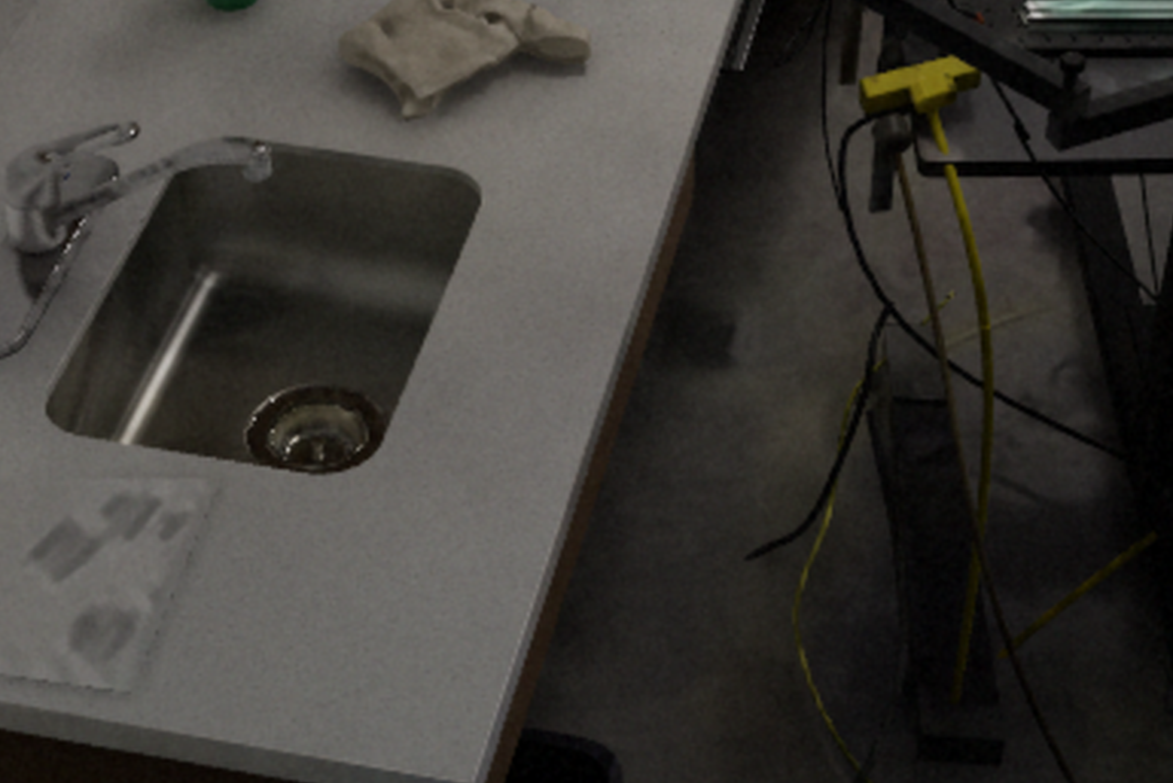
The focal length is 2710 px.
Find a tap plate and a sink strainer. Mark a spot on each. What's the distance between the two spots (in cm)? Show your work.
Tap plate: at (28, 290), depth ~ 213.5 cm
Sink strainer: at (336, 434), depth ~ 228.9 cm
Offset across the image ~ 25.8 cm
Depth offset = 228.9 - 213.5 = 15.4 cm
Total distance = sqrt(offset across the image**2 + depth offset**2) = sqrt(25.8**2 + 15.4**2) = 30.0 cm
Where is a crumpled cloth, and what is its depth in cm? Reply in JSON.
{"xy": [476, 35], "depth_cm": 237.5}
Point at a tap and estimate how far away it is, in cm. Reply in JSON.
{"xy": [28, 233], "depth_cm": 215.2}
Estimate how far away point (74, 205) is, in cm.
213.8
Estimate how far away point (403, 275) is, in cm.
237.7
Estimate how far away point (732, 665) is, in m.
3.005
